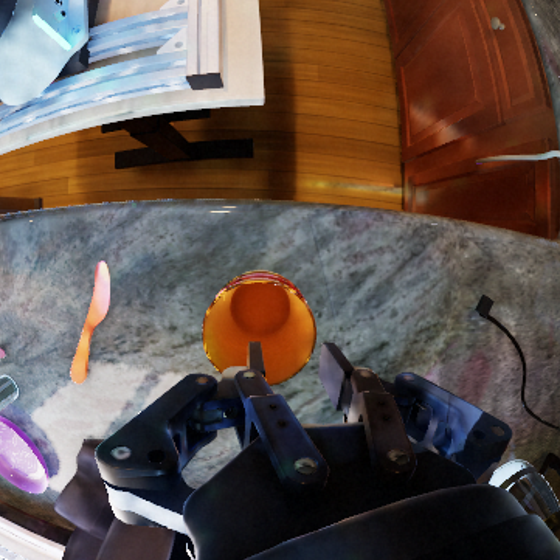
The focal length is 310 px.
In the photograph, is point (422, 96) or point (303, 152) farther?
point (303, 152)

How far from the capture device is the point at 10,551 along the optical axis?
28.1 centimetres

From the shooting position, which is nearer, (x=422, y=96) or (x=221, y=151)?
(x=422, y=96)

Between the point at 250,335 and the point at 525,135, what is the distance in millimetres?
674

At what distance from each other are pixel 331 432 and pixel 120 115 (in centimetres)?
41.1

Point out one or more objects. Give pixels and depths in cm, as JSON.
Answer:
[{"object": "orange plastic knife", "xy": [98, 315], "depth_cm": 31.3}]

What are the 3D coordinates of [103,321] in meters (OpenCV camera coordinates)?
(-0.206, 0.048, 0.317)

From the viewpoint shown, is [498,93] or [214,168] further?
[214,168]

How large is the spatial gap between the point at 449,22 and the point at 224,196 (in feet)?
3.36

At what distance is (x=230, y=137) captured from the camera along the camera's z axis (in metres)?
1.13

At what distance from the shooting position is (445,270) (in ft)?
1.08

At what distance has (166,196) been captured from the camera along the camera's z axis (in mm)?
1159

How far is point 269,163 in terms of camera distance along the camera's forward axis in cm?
116.2

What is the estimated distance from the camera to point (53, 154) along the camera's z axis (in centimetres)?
108.0

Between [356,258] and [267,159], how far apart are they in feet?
3.15

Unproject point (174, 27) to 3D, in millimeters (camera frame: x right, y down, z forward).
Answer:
(-110, -304, 265)

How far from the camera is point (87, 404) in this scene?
335mm

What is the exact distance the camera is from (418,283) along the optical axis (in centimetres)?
32.9
